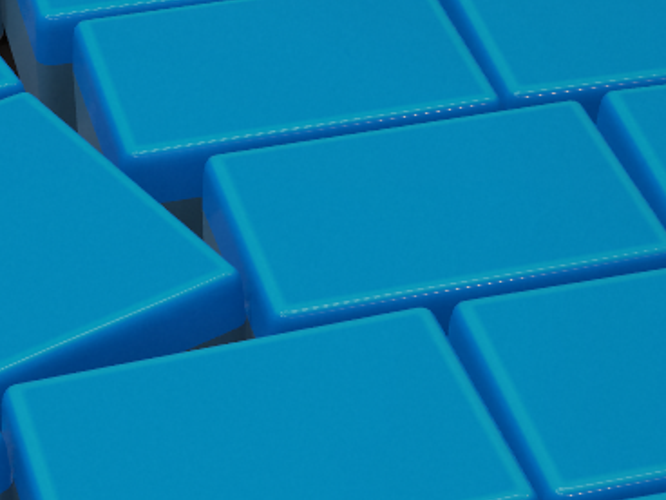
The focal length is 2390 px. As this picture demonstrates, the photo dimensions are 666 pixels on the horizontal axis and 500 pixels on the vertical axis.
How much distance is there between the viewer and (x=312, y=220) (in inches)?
11.29

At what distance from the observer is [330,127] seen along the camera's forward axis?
0.998ft

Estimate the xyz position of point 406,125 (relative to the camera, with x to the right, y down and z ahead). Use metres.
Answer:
(0.009, -0.016, 0.304)

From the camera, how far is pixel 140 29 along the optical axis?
32.3 centimetres

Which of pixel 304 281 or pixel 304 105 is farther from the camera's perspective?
pixel 304 105

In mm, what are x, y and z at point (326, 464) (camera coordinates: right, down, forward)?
(-1, 23, 251)

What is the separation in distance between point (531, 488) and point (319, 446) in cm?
2.3

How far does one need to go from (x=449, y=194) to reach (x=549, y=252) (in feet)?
0.053

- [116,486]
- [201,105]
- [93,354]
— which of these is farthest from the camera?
[201,105]

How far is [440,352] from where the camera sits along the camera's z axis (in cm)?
26.6

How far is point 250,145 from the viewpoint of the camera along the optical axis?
302 millimetres

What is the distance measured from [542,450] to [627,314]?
26mm

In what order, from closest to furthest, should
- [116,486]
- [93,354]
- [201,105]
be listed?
[116,486] < [93,354] < [201,105]

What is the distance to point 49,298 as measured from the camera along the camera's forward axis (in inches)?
10.79

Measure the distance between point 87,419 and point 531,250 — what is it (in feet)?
0.193

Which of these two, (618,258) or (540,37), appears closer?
(618,258)

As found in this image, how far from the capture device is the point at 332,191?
0.292m

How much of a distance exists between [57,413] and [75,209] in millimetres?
38

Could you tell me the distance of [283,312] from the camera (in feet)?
0.894

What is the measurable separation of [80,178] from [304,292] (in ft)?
0.119

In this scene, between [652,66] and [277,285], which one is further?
[652,66]

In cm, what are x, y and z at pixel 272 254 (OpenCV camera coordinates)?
(-0.7, 0.1, 28.1)

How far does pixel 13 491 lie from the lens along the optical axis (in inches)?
10.29
